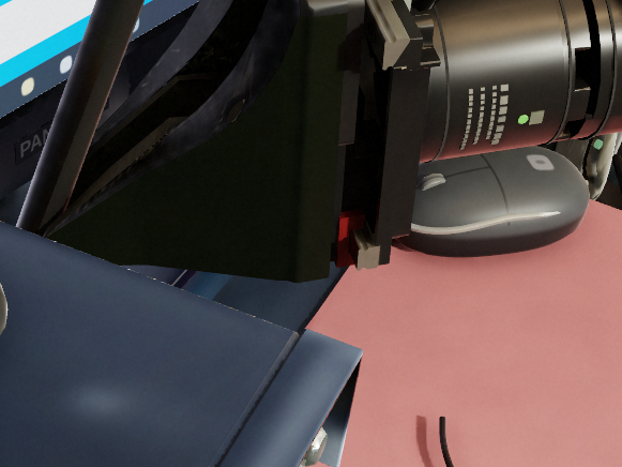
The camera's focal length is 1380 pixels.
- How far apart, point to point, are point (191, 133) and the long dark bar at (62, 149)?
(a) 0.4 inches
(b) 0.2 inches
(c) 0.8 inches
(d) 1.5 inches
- (d) 1.5 inches
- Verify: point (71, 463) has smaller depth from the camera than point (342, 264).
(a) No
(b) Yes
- (b) Yes
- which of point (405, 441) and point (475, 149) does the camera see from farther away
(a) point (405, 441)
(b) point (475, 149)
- (a) point (405, 441)
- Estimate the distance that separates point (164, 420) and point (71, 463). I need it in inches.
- 0.6 inches
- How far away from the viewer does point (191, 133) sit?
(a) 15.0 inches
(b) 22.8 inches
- (a) 15.0 inches
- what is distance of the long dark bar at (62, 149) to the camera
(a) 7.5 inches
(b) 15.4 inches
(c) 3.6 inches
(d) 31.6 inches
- (b) 15.4 inches
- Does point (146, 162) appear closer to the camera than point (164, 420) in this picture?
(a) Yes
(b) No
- (b) No
